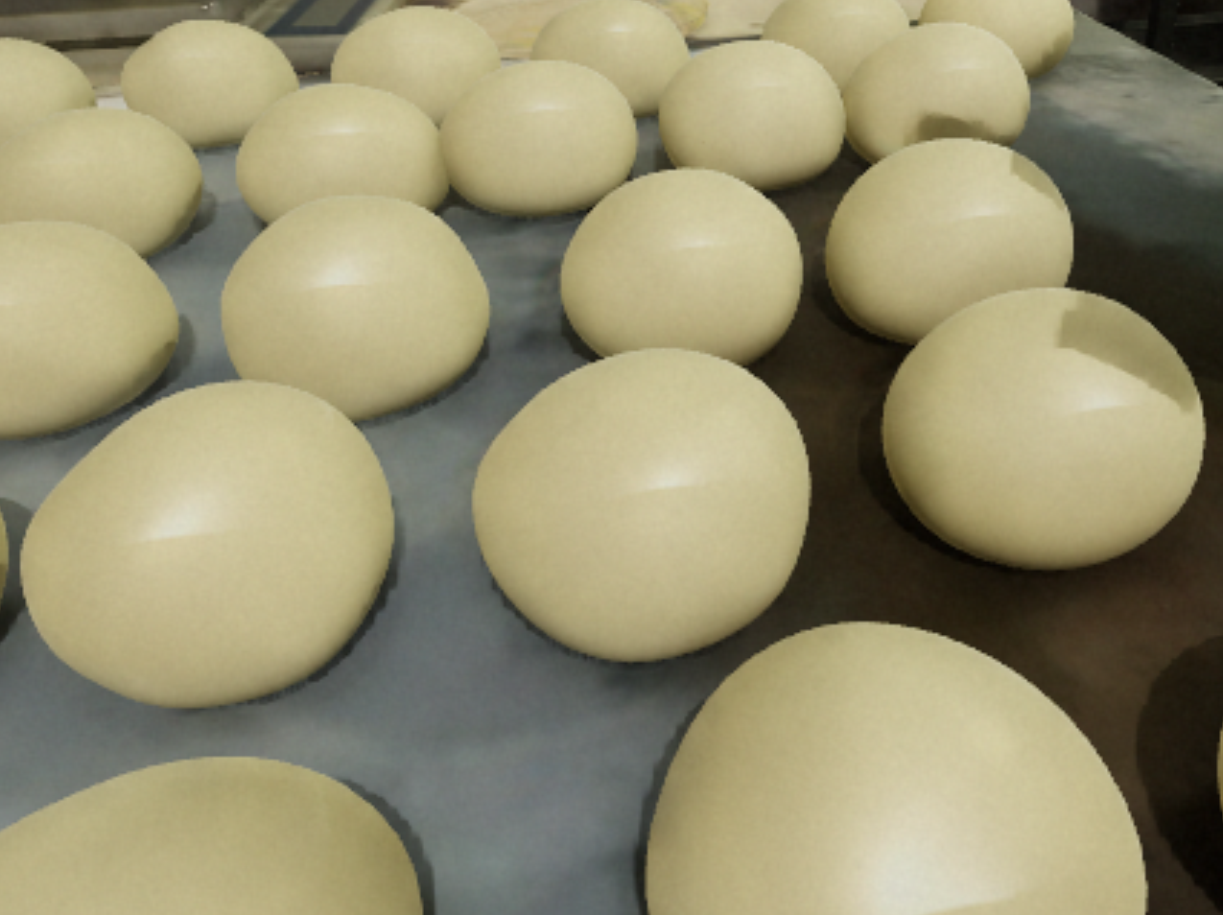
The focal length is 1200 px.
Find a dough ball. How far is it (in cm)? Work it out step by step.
Pixel: (637, 553)
Endpoints: (495, 580), (799, 428)
Size in the image = √((799 - 495)² + (580 - 428)²) = 340 px
Real size ≈ 5.6 cm
Depth = focal length · real size / size in the image = 1200 · 5.6 / 340 = 19.8 cm
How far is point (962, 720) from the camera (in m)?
0.13
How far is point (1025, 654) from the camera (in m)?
0.20
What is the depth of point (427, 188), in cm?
35.2
